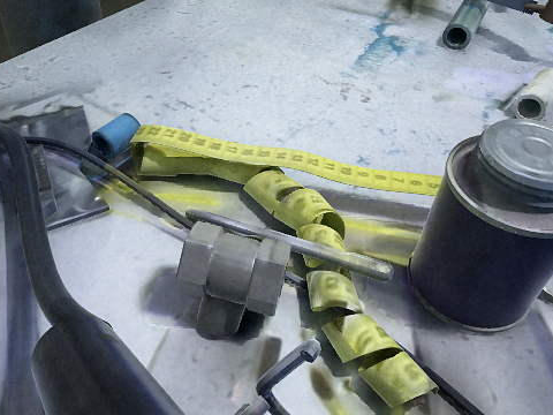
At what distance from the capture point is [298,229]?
28.9 centimetres

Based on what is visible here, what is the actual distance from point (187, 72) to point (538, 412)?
0.336m

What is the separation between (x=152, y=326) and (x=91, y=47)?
0.293m

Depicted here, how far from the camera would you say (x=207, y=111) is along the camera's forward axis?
38.9cm

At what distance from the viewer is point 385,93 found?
41.7 cm

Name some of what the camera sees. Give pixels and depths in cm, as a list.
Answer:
- short blue tube (111, 138): 33.0 cm
- yellow measuring tape (283, 201): 29.6 cm
- dark metal can (491, 271): 23.5 cm
- grey-green plastic tube (472, 17): 46.8 cm

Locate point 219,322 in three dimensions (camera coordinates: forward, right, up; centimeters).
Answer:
(24.8, -2.7, -5.5)

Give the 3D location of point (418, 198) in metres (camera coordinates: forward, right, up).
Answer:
(0.334, 0.090, 0.005)

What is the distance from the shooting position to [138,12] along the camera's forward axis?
49.9cm

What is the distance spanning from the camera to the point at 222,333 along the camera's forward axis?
252 millimetres

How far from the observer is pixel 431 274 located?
0.263 meters

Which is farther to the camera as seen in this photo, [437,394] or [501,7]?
[501,7]

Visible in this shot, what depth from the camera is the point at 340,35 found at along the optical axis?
483 millimetres

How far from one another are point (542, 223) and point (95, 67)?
1.161 feet

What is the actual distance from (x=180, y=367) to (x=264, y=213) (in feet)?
0.360

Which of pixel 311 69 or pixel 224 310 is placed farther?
pixel 311 69

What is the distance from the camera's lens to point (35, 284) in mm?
217

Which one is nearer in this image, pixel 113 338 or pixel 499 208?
pixel 113 338
